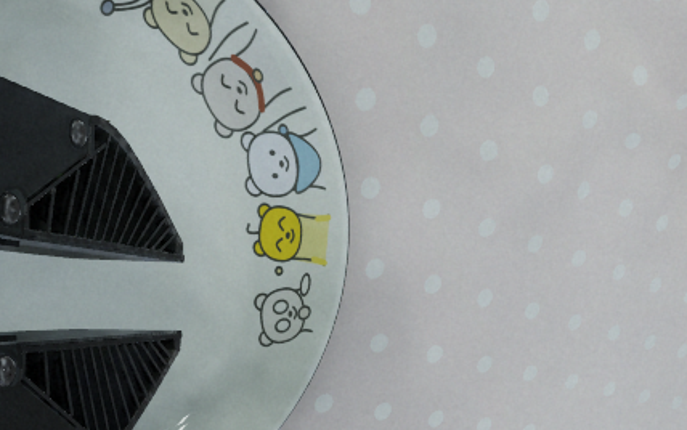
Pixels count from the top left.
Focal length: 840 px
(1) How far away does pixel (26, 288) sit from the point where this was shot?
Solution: Its depth is about 27.4 cm.
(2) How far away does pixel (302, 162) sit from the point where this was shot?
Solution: Its depth is about 28.4 cm.
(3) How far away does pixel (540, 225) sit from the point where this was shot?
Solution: Its depth is about 37.9 cm.
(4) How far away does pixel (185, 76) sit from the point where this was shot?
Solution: Its depth is about 27.4 cm.
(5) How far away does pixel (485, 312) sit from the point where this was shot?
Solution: Its depth is about 38.1 cm.
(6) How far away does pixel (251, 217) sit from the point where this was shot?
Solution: Its depth is about 29.6 cm.
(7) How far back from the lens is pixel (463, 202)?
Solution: The depth is 35.7 cm.
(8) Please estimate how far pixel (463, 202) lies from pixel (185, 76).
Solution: Straight line: 13.4 cm.
